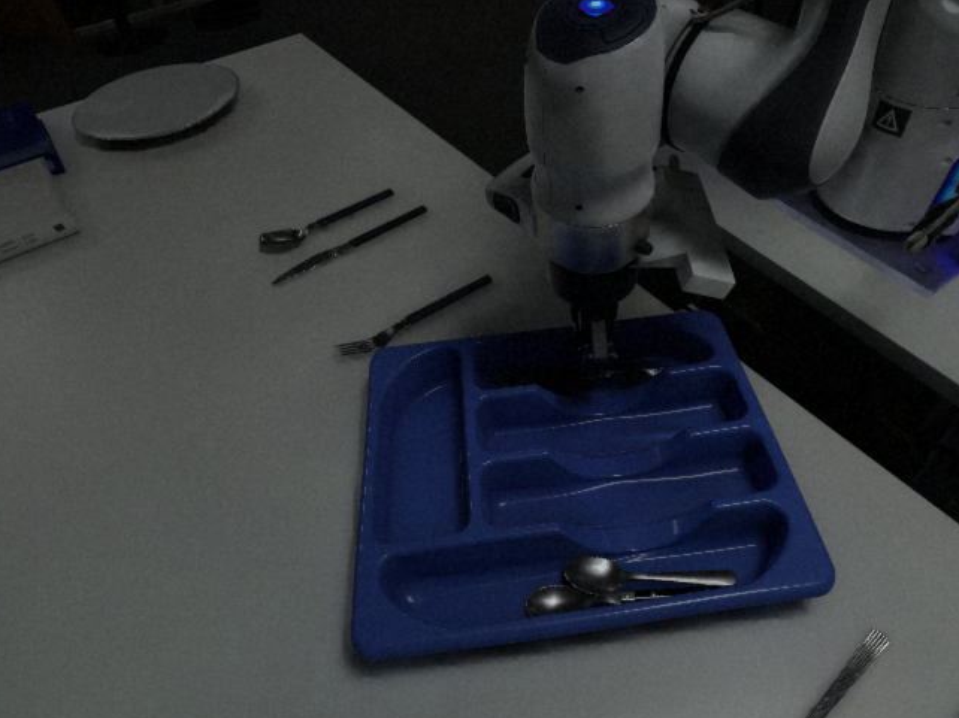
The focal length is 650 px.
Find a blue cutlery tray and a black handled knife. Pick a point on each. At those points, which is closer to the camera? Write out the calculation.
Blue cutlery tray: pixel (507, 470), depth ≈ 54.8 cm
Black handled knife: pixel (283, 276), depth ≈ 78.9 cm
Comparison: 54.8 < 78.9
Closer: blue cutlery tray
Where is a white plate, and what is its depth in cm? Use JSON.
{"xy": [129, 103], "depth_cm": 113.2}
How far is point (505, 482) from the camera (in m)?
0.557
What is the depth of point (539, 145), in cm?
40.7
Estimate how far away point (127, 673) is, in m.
0.484
